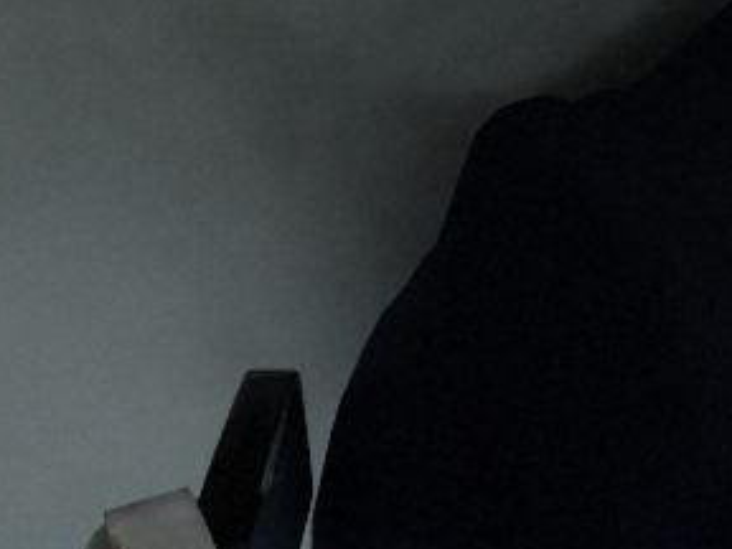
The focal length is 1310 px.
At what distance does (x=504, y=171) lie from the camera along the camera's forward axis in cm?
14.4

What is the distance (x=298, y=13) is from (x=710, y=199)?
0.077m

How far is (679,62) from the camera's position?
174 mm

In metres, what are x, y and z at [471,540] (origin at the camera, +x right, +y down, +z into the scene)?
(0.011, 0.028, 0.139)

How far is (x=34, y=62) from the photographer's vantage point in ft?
0.637

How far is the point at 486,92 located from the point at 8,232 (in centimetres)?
7.7

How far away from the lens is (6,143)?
0.198 m

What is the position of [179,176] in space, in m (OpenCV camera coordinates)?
(-0.028, -0.015, 0.207)

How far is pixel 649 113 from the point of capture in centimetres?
16.0

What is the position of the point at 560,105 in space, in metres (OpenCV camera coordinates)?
(0.023, -0.020, 0.151)

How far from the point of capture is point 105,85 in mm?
198

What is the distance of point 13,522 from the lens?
0.225 meters

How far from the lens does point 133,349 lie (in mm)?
217

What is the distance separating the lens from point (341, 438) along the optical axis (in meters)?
0.181
